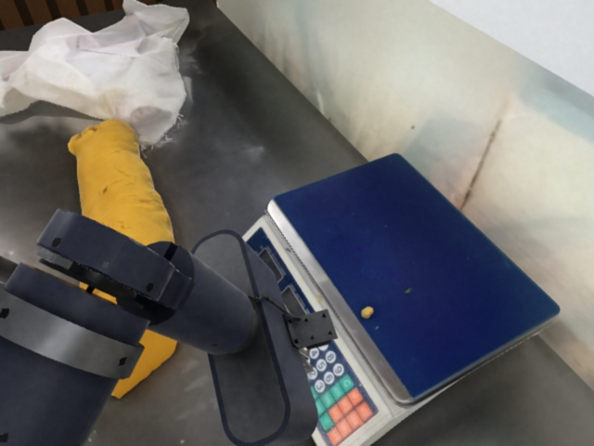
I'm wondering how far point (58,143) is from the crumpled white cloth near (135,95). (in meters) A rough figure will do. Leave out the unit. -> 0.18
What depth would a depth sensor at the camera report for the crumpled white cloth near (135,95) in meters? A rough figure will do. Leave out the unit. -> 0.86
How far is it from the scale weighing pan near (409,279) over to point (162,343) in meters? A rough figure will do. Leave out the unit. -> 0.32
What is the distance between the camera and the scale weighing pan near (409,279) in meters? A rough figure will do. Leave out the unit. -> 0.55
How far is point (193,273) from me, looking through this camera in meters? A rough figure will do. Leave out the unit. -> 0.24
